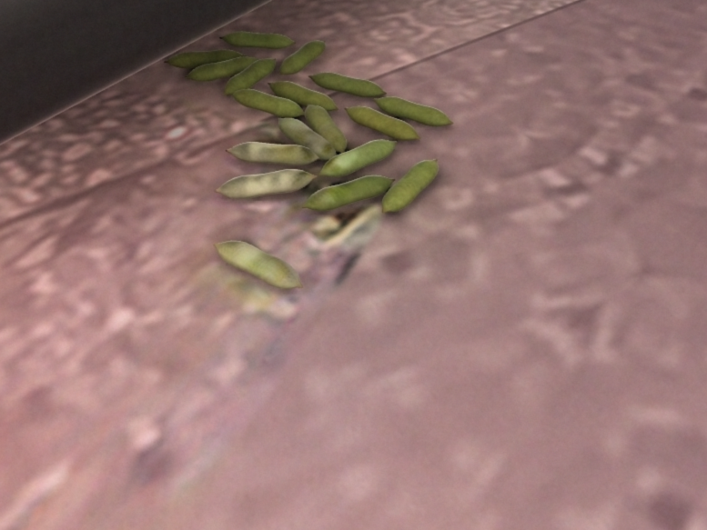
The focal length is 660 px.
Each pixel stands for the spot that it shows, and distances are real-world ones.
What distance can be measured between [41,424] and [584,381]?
0.200 m

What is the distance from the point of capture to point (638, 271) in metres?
0.292

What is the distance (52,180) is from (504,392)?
0.791 feet

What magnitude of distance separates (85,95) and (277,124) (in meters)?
0.111

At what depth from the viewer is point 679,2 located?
1.595ft

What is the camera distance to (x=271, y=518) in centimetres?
21.7

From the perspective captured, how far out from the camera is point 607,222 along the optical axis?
12.37 inches

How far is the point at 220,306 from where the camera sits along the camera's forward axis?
0.907 feet

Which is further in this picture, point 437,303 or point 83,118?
point 83,118

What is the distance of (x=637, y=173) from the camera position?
0.341 m

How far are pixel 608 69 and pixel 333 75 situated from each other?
0.592ft

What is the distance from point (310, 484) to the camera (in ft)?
0.736

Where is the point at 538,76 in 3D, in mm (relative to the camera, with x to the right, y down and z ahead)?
(117, -120, 407)

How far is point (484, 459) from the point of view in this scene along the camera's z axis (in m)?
0.230

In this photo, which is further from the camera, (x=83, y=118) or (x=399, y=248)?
(x=83, y=118)

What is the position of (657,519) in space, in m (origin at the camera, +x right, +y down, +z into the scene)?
(0.100, 0.084, 0.216)

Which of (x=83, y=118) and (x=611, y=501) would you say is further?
(x=83, y=118)
